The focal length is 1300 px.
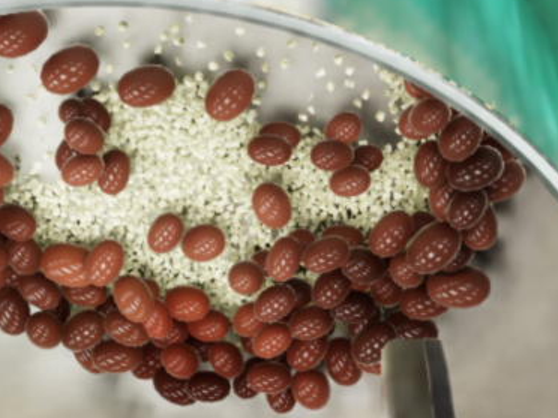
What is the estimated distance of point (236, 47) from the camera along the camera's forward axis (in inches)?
7.72

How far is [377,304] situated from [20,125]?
67 mm

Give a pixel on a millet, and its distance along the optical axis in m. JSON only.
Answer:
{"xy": [179, 162], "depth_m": 0.207}

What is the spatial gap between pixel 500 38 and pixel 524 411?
0.068 meters

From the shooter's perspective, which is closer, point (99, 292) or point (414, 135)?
point (414, 135)

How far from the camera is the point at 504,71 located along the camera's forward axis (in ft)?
0.492

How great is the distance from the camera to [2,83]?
0.203 m

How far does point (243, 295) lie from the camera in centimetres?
22.4

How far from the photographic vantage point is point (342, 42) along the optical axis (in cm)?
12.9

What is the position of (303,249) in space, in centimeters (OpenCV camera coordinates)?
(0.4, 0.7, 21.1)

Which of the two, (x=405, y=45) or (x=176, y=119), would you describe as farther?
(x=176, y=119)

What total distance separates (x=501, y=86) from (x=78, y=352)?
0.108m

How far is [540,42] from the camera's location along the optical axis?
0.172 metres

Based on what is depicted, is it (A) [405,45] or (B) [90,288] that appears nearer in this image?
(A) [405,45]

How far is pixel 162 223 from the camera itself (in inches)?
8.25

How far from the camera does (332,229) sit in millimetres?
212

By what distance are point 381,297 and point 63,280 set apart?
53 millimetres

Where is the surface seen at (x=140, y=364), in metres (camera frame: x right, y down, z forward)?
(-0.024, 0.027, 0.232)
